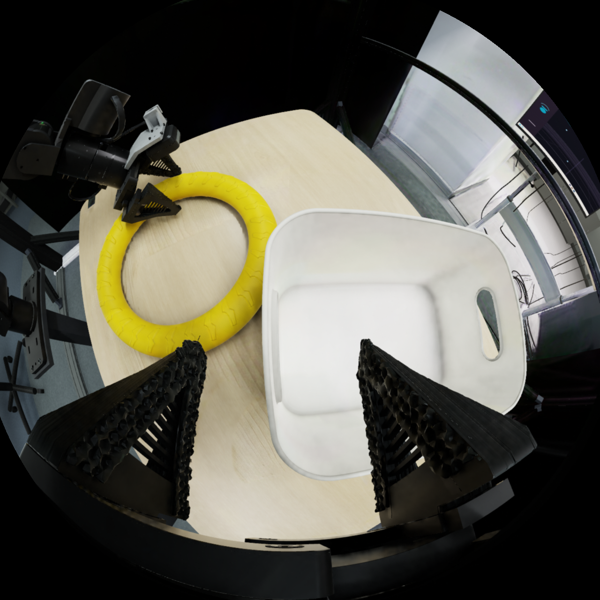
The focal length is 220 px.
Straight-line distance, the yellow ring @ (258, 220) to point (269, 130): 28.7 cm.
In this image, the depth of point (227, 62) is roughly 59.9 cm.
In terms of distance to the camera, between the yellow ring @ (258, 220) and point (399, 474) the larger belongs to the yellow ring @ (258, 220).
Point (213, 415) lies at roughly 23.3 cm from the camera.
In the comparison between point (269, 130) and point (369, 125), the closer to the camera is point (269, 130).
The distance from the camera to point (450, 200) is 122.7 cm.
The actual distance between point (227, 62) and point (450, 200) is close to 164.1 cm.
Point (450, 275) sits 25.5 cm from the camera.
